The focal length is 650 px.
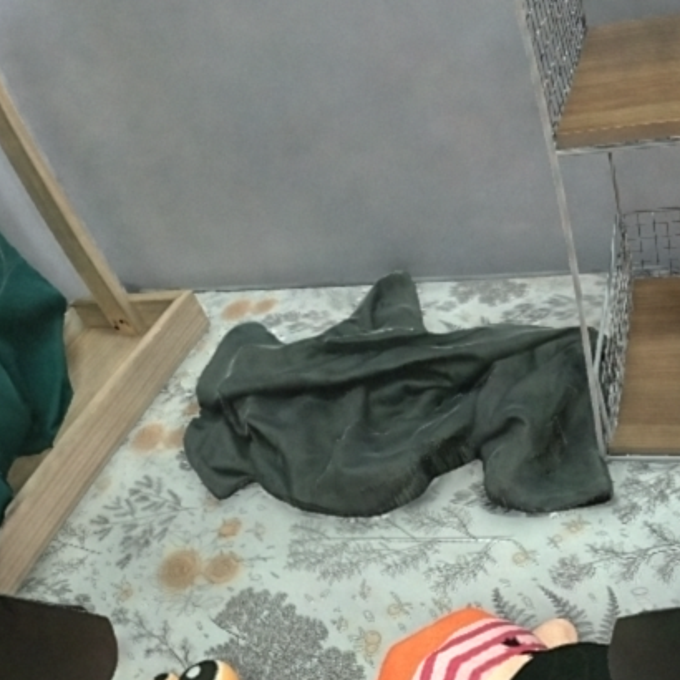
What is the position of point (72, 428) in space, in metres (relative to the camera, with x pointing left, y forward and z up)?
(0.265, 0.603, -0.093)

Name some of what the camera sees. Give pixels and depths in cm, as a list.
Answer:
- dark grey crumpled garment [526,402]: 45.7 cm
- wooden clothes rack [115,395]: 63.9 cm

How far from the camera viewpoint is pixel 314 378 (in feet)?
1.815

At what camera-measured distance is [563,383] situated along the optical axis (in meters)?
0.473

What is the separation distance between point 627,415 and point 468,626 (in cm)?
20.3

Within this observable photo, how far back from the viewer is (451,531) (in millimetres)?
437

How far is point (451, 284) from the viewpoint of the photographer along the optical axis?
0.655 m

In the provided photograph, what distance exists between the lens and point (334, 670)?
1.264 ft

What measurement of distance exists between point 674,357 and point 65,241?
2.149 feet

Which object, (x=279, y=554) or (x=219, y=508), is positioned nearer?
(x=279, y=554)

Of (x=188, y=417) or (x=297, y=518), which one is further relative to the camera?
(x=188, y=417)

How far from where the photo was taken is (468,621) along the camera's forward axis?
1.060ft

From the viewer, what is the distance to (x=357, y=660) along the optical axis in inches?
15.18

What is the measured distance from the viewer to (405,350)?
535mm

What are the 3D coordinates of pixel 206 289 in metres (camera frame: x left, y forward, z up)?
(0.183, 0.871, 0.067)

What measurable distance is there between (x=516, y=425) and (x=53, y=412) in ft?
1.709

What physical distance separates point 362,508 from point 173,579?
16.7 cm
